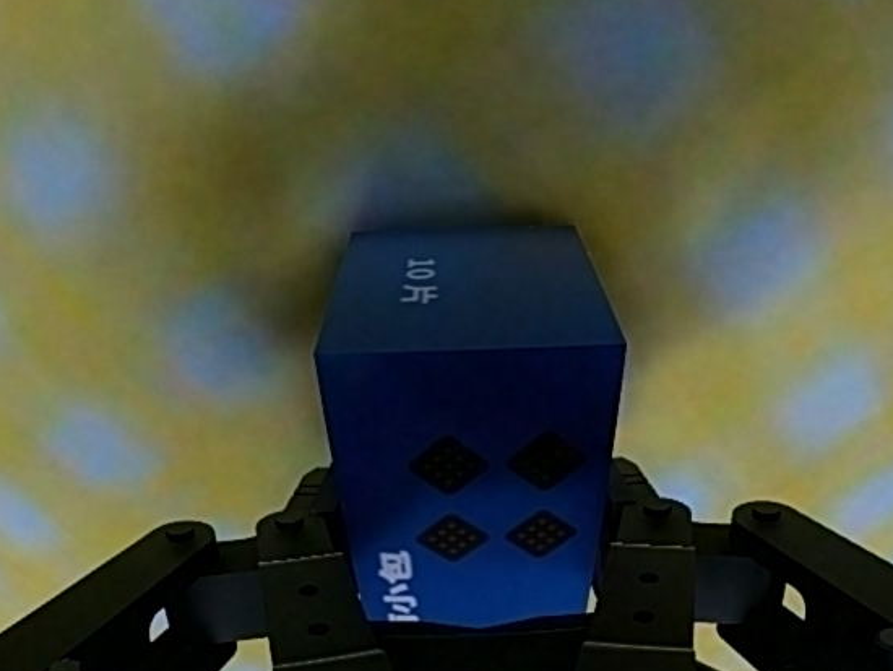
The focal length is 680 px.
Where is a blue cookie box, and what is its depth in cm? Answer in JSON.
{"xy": [444, 514], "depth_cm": 11.2}
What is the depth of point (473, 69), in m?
0.124
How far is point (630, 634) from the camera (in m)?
0.067
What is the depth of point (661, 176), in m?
0.135
